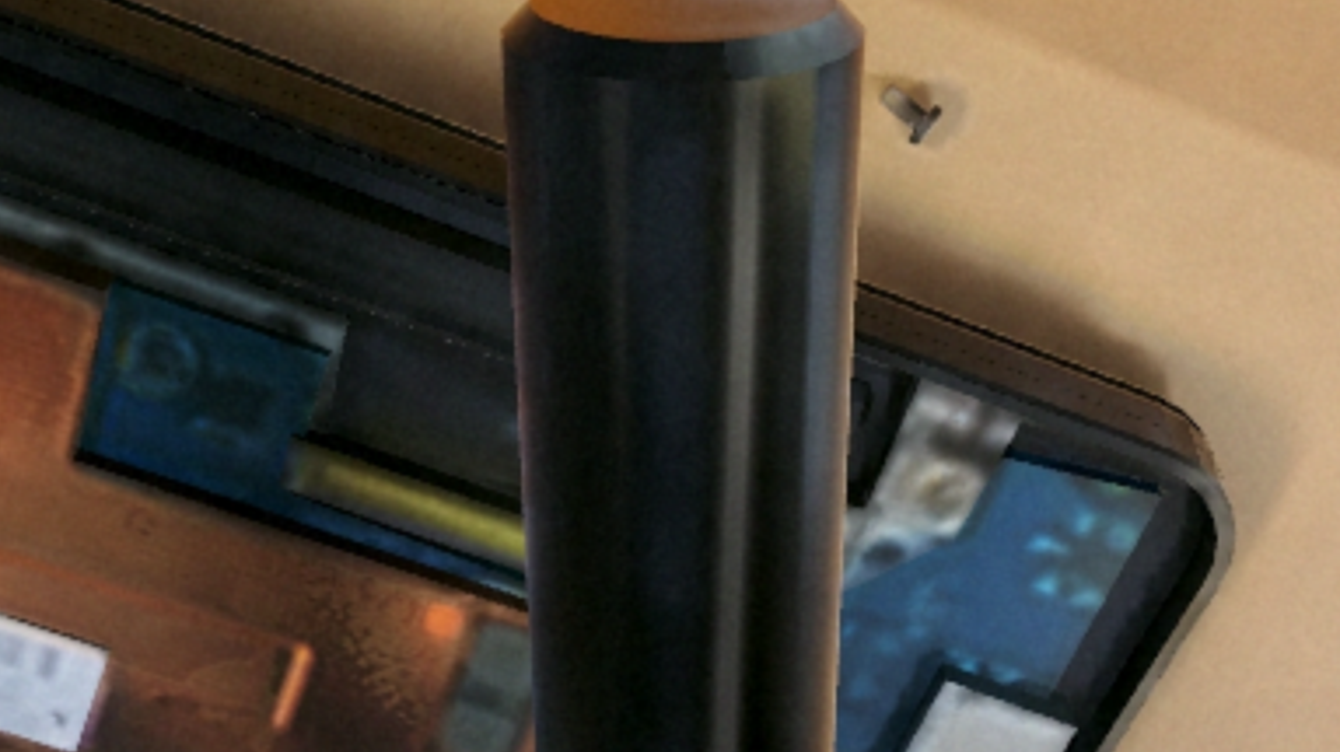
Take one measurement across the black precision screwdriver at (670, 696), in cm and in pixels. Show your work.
Real size ~ 1.8 cm
Opposite edges: (531, 696), (836, 696)
Size in pixels = 836 - 531 = 305 px
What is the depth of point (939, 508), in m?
0.179
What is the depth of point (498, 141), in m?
0.170
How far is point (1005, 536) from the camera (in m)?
0.181
